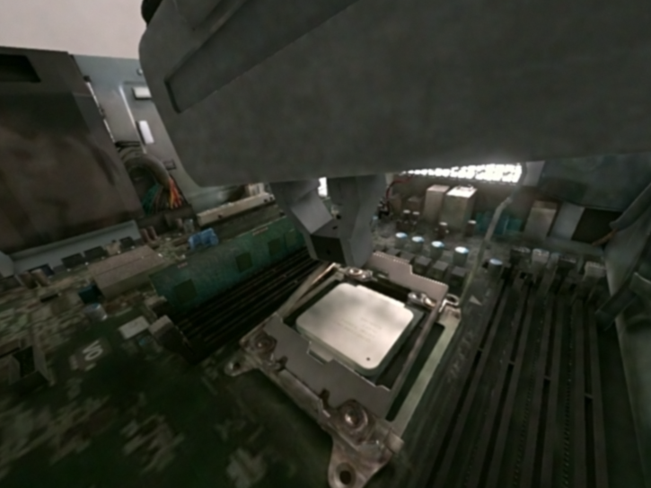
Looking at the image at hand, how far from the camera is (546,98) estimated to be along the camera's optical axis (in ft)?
0.150

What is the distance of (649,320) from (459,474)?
103 mm

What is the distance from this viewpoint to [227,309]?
0.129 metres

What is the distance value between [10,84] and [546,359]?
32.2cm

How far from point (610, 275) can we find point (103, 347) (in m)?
0.273

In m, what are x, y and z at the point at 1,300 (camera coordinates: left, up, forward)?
(0.215, -0.038, 0.156)

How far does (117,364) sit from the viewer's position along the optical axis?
0.108 meters

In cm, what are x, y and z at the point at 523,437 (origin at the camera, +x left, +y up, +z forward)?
(-6.1, -6.0, 7.8)

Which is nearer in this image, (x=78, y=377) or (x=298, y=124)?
(x=298, y=124)

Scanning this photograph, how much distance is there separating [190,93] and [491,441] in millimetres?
176

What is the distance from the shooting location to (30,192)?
0.162 m

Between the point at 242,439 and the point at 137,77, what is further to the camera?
the point at 137,77

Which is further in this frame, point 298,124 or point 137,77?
point 137,77

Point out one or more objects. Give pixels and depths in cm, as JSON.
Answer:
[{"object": "green ram stick", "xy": [222, 271], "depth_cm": 14.0}]

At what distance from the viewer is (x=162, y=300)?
0.116 m

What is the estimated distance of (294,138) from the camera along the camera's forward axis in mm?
86

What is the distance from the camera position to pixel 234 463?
0.074 m

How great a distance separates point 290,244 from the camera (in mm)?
176
